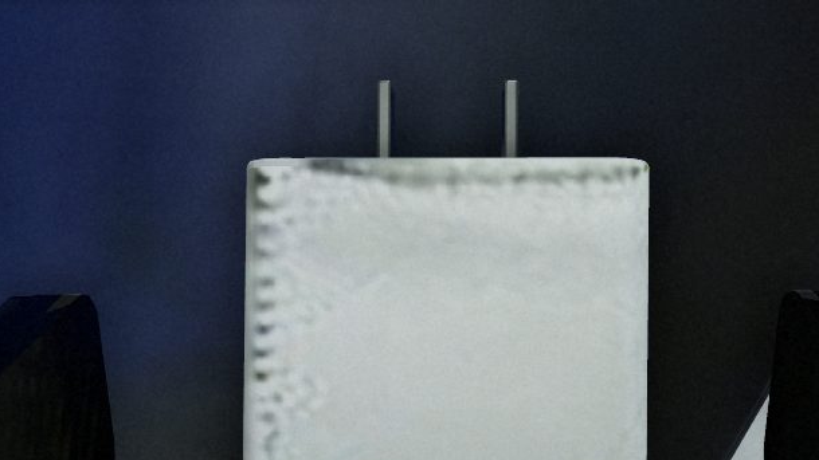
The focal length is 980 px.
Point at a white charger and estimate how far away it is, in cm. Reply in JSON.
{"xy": [488, 455], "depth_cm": 8.8}
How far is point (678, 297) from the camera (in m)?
0.114
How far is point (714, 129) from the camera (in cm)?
11.0
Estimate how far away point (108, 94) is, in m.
0.111
